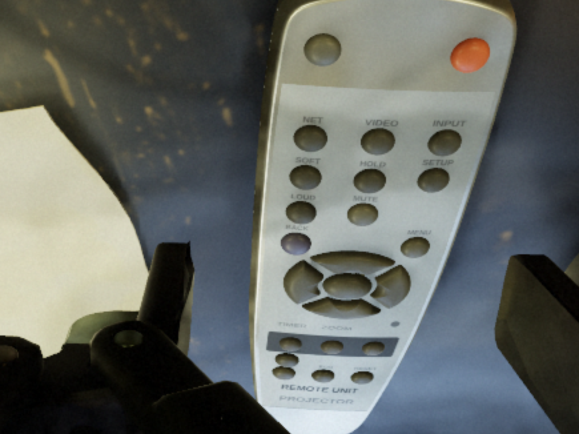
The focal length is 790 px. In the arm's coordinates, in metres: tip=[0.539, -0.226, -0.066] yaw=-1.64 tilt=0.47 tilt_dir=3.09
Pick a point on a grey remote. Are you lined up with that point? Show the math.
Grey remote: at (361, 177)
Where the gripper would land: (335, 219)
Error right in the picture ≈ 0.003 m
Error up in the picture ≈ 0.014 m
Picture right, in the arm's axes = (cos(yaw), sin(yaw)) = (cos(-1.64), sin(-1.64)) = (-0.069, -0.998)
Picture up, in the arm's axes = (-sin(yaw), cos(yaw)) = (0.998, -0.069)
Move = error right × picture right + error up × picture up = 0.003 × (-0.069, -0.998) + 0.014 × (0.998, -0.069) = (0.014, -0.004) m
Goal = tip + move = (0.539, -0.226) + (0.014, -0.004) = (0.553, -0.230) m
Length of the move = √(0.014² + (-0.004)²) = 0.015 m
Lined up (within 0.02 m)? 0.015 < 0.02, so yes
